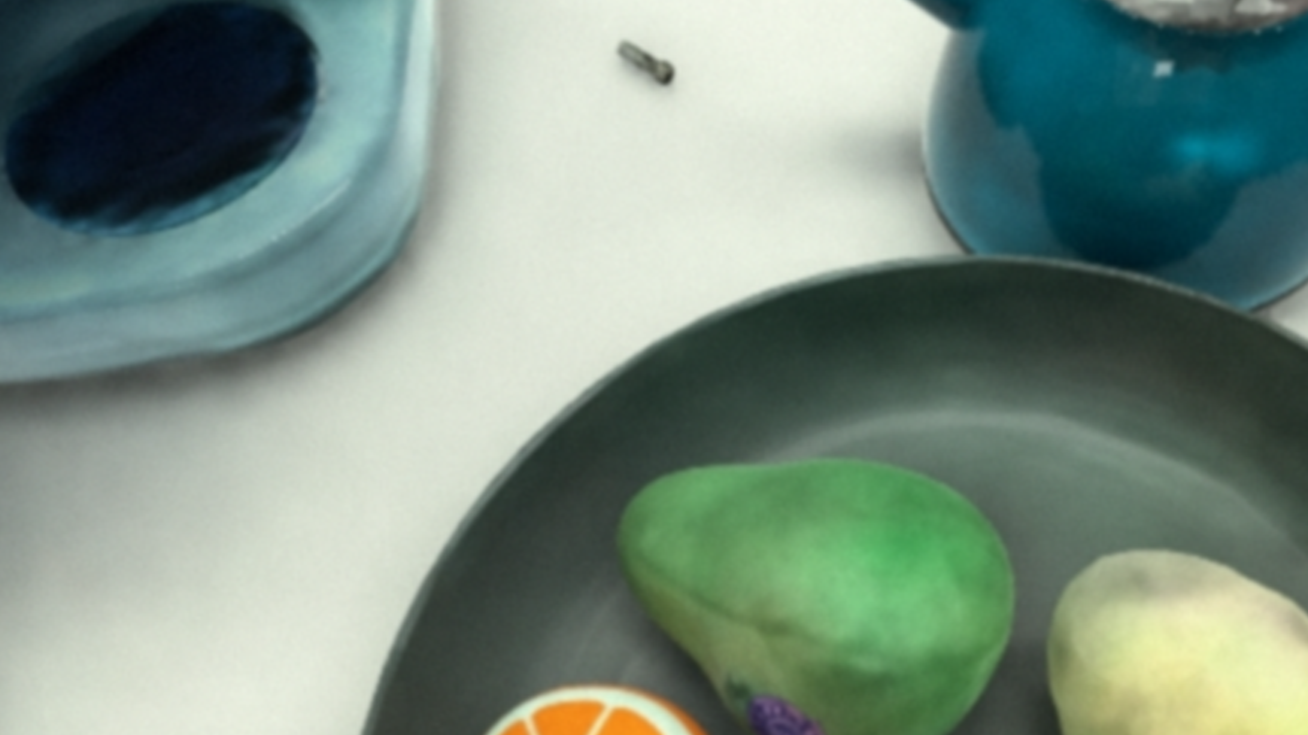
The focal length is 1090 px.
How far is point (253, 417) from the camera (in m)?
0.296
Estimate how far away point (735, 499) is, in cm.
21.5
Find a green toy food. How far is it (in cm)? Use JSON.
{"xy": [808, 645], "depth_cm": 19.7}
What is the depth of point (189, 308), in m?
0.271
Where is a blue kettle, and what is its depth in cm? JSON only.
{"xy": [1260, 147], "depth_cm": 24.7}
